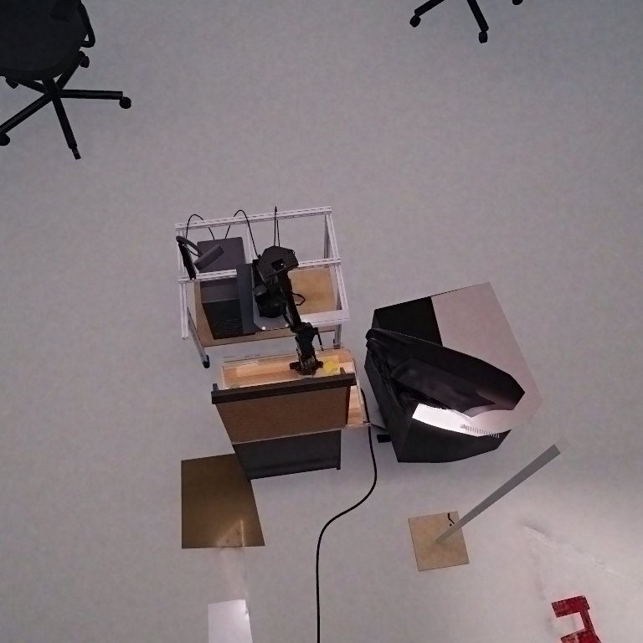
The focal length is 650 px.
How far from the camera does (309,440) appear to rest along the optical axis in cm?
201.5

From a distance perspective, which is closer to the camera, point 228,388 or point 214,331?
point 228,388

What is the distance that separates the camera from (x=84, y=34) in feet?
9.160

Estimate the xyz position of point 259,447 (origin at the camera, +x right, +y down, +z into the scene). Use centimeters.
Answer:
(-19.1, 38.6, 200.1)

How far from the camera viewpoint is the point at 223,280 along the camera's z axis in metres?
2.228

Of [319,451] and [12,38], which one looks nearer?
[319,451]

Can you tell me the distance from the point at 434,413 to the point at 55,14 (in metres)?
2.036

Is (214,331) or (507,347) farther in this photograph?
(214,331)

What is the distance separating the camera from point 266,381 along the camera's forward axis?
6.557 ft

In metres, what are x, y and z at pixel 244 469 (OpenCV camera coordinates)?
(-0.263, 0.501, 2.213)

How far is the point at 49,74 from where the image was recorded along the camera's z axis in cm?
267.8

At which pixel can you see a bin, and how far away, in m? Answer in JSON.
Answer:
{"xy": [461, 320], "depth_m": 2.149}

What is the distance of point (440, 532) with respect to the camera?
2.310 meters

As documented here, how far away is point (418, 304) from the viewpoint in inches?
85.76

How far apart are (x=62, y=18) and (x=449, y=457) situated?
7.220 ft

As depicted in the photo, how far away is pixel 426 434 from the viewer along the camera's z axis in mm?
2148

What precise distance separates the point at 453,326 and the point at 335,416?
0.558m

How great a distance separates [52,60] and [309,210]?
1318 millimetres
